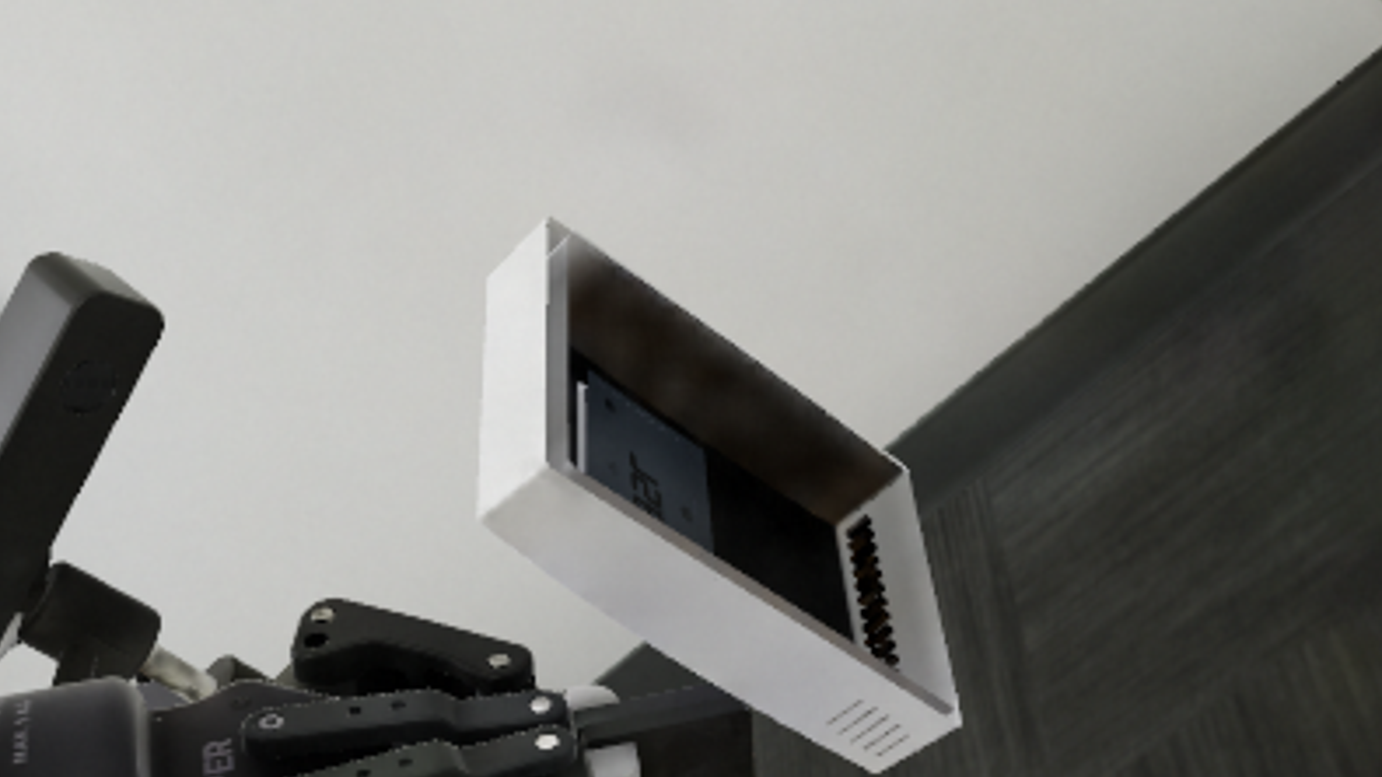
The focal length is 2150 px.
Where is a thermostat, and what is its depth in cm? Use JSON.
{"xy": [771, 540], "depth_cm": 50.3}
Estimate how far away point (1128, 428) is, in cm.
210.3
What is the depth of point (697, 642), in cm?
43.6
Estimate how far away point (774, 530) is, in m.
0.507
